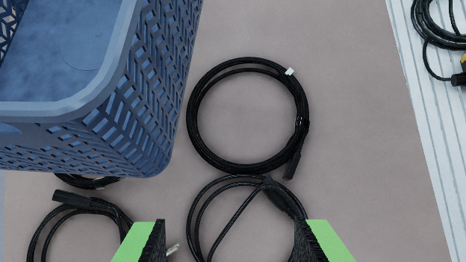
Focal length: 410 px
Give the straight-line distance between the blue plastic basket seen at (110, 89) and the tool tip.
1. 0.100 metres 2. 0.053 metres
1
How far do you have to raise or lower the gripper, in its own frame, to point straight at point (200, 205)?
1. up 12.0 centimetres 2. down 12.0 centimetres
2
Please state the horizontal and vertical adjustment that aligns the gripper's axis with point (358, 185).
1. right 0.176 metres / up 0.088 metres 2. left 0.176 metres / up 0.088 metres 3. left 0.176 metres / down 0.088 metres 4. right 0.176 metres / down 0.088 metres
4
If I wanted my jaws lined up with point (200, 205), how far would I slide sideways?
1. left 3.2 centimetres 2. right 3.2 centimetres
1
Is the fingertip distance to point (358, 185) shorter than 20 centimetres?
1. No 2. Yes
1
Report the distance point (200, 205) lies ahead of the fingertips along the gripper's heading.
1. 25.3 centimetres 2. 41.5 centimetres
2
